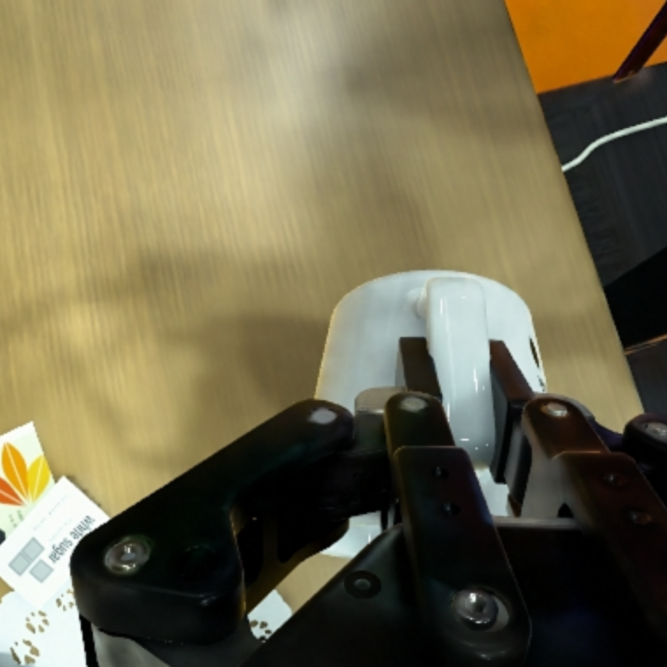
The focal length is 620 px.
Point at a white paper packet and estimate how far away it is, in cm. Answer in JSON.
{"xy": [35, 580], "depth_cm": 30.3}
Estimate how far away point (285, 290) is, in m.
0.327
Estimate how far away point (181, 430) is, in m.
0.317
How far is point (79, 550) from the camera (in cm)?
8.4
